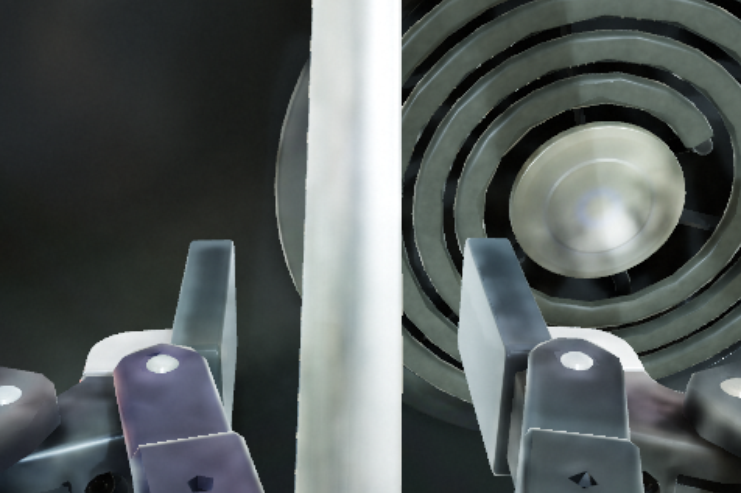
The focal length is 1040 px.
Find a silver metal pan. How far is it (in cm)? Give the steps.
Location: (355, 423)
Endpoints: (305, 223), (401, 223)
Size in the image = 401 - 305 = 96 px
Actual size: about 2.1 cm
Depth = focal length * actual size / size in the image = 1040 * 2.1 / 96 = 22.8 cm
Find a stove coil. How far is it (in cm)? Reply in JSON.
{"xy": [621, 171], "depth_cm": 28.2}
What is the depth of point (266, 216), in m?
0.302
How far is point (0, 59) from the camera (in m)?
0.280
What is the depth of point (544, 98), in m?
0.271
